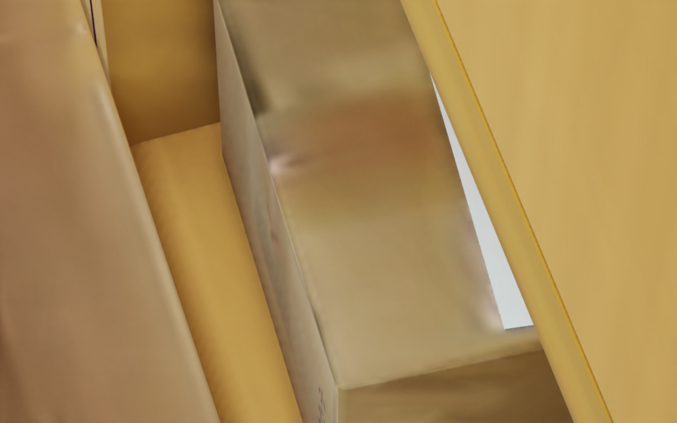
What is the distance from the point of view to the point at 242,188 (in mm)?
865

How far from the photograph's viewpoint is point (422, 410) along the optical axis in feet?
2.527

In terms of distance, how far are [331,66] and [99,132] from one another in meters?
0.091

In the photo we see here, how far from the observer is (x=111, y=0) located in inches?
33.01

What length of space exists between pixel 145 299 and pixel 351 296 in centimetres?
8.5

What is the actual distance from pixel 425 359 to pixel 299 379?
0.087 metres

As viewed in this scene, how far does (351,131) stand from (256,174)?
4.2 cm

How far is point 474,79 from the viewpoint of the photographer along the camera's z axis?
37.8cm

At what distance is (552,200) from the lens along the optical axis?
0.352 m

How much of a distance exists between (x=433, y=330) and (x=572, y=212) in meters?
0.415

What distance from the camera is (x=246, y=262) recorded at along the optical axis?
0.881 meters

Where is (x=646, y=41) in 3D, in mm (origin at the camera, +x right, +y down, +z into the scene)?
(33, -18, 294)

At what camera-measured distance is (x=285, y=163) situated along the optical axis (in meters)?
0.786

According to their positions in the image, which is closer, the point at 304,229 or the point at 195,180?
the point at 304,229

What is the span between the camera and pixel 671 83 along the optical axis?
0.950ft

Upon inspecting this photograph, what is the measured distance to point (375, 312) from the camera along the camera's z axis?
761 millimetres

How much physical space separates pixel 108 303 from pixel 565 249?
0.479m

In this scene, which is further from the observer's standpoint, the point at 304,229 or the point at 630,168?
the point at 304,229

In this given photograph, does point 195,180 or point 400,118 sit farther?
point 195,180

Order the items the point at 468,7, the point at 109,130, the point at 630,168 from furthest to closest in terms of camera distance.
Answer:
1. the point at 109,130
2. the point at 468,7
3. the point at 630,168

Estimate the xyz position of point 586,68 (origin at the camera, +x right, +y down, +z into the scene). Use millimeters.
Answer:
(29, -17, 320)

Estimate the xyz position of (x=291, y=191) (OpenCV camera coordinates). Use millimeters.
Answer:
(-14, -6, 781)

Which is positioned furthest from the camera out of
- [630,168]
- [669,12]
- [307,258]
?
[307,258]
